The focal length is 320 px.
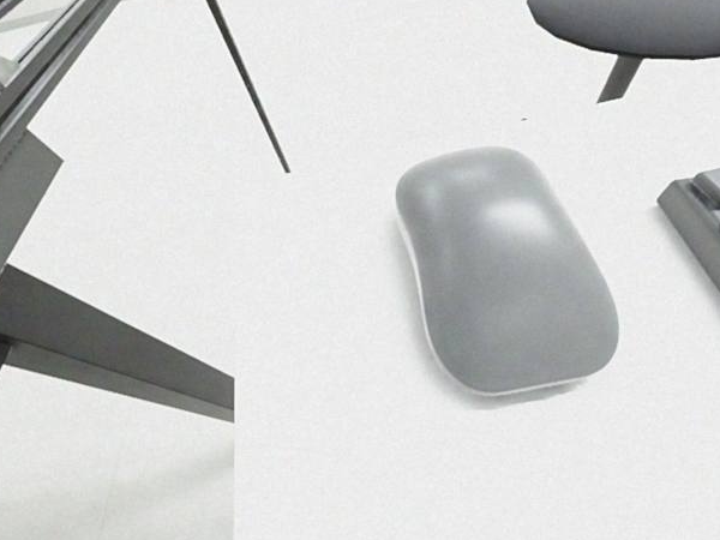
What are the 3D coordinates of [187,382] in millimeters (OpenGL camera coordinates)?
(-210, -138, -394)

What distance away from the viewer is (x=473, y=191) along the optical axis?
103mm

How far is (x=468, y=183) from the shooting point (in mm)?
106

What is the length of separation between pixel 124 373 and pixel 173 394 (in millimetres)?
84

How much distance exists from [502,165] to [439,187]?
2.3 cm

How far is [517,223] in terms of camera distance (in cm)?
9.6

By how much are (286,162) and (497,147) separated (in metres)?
0.952

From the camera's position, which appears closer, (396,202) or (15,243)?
(396,202)

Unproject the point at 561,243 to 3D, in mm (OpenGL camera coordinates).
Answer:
(61, 8, -94)

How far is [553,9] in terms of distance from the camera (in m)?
0.606

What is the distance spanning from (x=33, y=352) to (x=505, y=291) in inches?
13.21

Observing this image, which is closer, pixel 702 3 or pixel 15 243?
pixel 15 243

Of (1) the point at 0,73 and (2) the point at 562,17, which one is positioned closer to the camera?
(1) the point at 0,73

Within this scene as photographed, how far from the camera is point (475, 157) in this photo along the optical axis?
0.374ft

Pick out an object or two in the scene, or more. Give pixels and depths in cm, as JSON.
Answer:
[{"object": "mouse", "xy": [499, 239], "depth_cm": 9.5}]

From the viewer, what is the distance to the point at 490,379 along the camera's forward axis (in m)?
0.093

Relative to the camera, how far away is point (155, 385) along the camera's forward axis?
1.135ft

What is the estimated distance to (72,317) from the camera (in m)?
0.271
